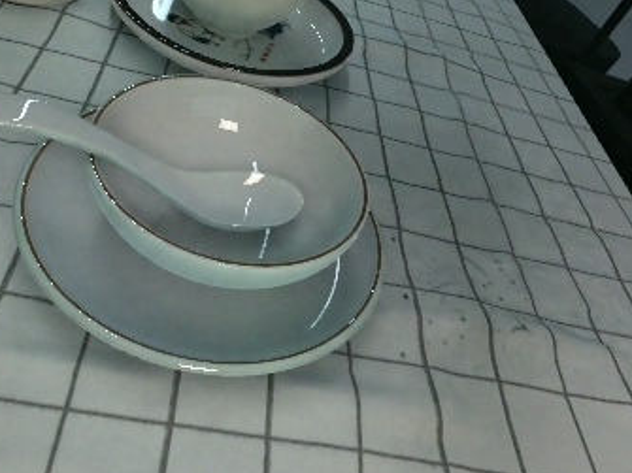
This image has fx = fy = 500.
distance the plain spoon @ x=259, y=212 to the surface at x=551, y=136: 12.6 inches
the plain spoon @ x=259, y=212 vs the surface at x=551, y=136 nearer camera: The plain spoon @ x=259, y=212
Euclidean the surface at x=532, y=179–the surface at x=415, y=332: 8.1 inches
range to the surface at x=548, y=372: 10.7 inches
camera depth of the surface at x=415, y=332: 10.1 inches
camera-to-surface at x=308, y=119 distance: 10.4 inches
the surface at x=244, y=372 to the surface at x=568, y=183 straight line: 13.1 inches
